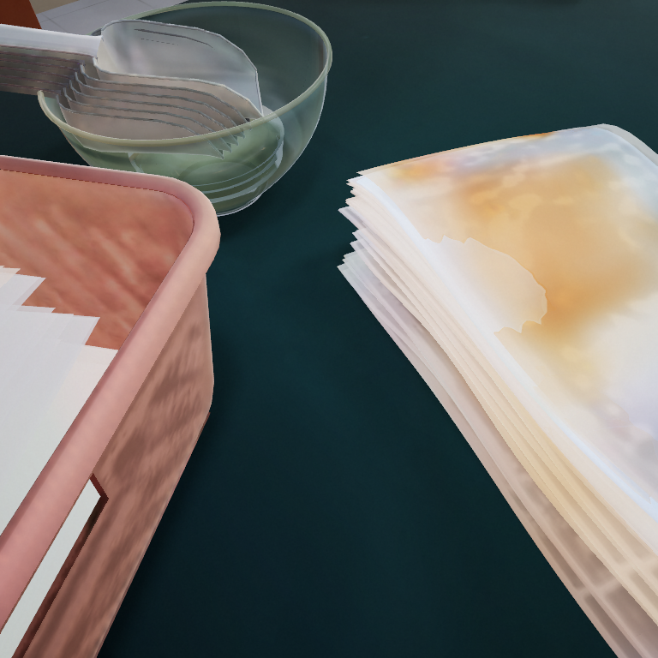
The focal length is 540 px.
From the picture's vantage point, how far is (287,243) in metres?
0.256

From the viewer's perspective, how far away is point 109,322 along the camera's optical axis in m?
0.182

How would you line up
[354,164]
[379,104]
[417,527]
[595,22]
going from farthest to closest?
[595,22]
[379,104]
[354,164]
[417,527]

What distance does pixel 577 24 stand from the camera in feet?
1.255

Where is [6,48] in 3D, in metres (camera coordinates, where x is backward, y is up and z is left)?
(-0.209, 0.108, 0.124)

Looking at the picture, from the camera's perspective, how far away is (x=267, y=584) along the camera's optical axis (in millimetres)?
162

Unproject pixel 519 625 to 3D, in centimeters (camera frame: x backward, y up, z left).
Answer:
(-15.2, -8.3, -5.3)

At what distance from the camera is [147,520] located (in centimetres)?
14.4

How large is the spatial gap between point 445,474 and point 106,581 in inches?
4.18

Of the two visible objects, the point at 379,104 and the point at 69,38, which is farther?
the point at 379,104

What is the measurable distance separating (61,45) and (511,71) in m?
0.263

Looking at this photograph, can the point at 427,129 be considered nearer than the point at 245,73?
No

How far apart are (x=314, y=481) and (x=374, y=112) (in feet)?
0.759

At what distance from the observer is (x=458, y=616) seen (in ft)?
0.507

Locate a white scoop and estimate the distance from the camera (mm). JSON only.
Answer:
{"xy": [239, 73], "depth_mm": 259}

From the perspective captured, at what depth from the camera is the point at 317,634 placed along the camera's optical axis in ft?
0.503

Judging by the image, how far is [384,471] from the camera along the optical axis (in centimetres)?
18.3

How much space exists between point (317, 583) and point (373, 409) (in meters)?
0.062
